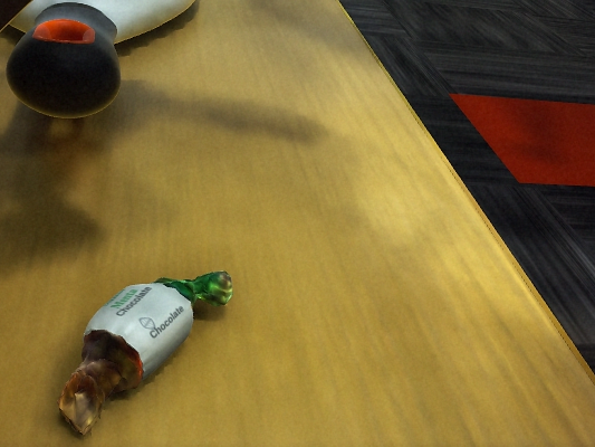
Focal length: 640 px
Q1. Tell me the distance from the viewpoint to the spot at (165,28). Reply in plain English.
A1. The z-distance from the camera to the spot at (165,28) is 0.363 meters.

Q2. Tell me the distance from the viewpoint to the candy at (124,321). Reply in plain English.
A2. The z-distance from the camera to the candy at (124,321) is 0.148 meters.

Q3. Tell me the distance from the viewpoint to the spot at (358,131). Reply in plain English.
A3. The z-distance from the camera to the spot at (358,131) is 0.294 meters.

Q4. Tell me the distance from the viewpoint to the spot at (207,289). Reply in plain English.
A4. The z-distance from the camera to the spot at (207,289) is 0.168 meters.

